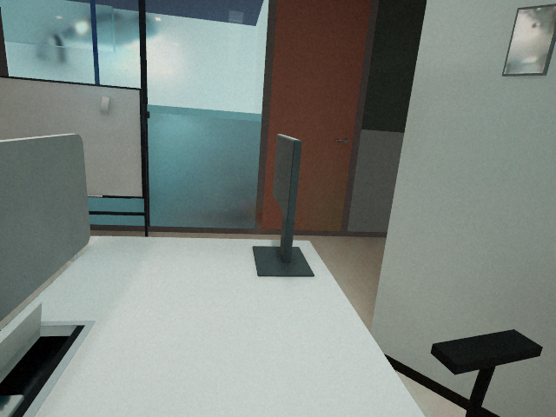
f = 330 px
distance from camera to the point at (233, 265):
95.5 centimeters
depth to the monitor at (285, 184):
86.5 centimeters
measured depth of the point at (129, 331):
63.5 centimeters
more distant of the point at (156, 247) / the point at (462, 360):
the point at (156, 247)
the point at (241, 352) depth (from camera):
60.3 centimeters
the point at (62, 210) vs the point at (23, 278) nearer:
the point at (23, 278)
3D dist the monitor at (285, 184) to the point at (462, 360):
56.3 centimeters
